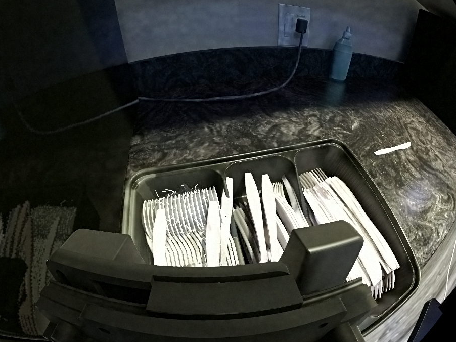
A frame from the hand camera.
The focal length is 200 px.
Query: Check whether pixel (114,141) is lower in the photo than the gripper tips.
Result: no
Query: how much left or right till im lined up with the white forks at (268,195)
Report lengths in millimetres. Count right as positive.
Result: +64
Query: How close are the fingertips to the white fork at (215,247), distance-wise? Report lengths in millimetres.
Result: 30
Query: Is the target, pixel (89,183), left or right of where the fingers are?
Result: left
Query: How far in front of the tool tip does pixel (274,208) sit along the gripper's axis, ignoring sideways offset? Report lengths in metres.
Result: 0.067
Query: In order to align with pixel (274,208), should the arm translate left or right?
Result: right
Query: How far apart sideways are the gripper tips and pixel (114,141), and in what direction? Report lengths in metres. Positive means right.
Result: -0.144
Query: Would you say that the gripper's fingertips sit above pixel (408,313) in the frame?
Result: yes
